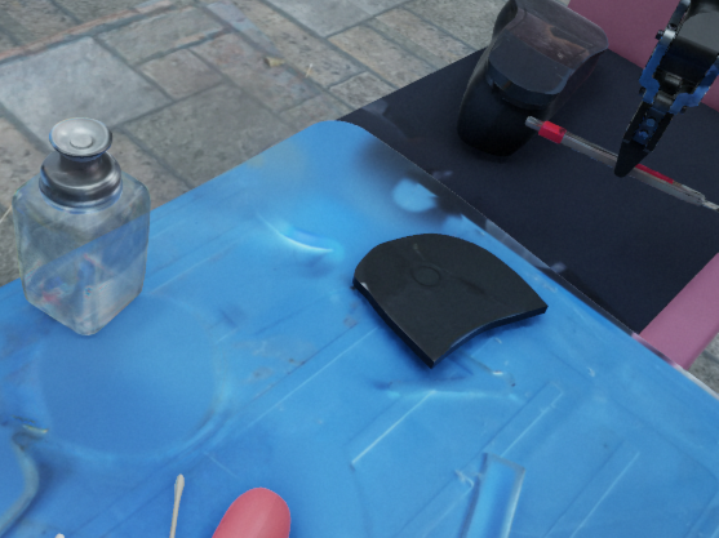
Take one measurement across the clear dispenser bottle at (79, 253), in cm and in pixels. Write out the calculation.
Actual span ≈ 6.7 cm
Edge pixels: (16, 255), (146, 251)
Span in pixels = √((146 − 16)² + (255 − 251)²) = 130 px
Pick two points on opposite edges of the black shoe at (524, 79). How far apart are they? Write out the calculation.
Actual span ≈ 8.2 cm
Edge pixels: (482, 55), (564, 103)
Span in pixels = √((564 − 482)² + (103 − 55)²) = 95 px
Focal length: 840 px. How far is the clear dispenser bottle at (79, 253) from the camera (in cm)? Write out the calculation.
Distance from the camera = focal length × actual span / span in pixels = 840 × 6.7 / 130 = 43.3 cm
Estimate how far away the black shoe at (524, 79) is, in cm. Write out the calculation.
Distance from the camera = focal length × actual span / span in pixels = 840 × 8.2 / 95 = 72.5 cm
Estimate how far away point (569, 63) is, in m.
0.723
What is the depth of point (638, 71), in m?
0.858
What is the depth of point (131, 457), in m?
0.415
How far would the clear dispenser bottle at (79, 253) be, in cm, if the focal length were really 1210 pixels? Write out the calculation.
Distance from the camera = focal length × actual span / span in pixels = 1210 × 6.7 / 130 = 62.4 cm
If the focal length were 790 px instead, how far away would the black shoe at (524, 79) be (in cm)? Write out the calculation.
Distance from the camera = focal length × actual span / span in pixels = 790 × 8.2 / 95 = 68.2 cm
